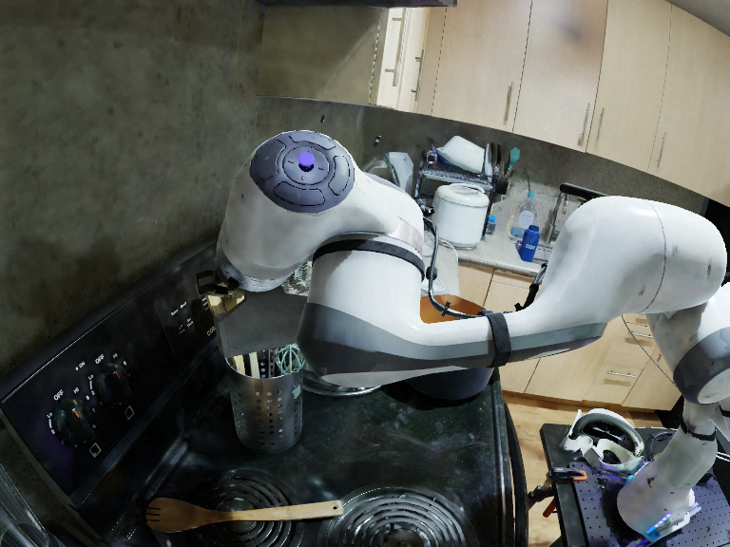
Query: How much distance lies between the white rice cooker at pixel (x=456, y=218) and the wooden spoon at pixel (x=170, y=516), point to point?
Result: 1537 millimetres.
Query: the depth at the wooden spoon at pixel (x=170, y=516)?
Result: 398 millimetres.
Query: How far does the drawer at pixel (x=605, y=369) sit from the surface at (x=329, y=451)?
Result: 1801 millimetres.
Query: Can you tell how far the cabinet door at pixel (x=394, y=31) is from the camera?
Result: 757 millimetres.
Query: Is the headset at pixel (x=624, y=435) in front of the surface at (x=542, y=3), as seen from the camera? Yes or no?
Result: Yes.
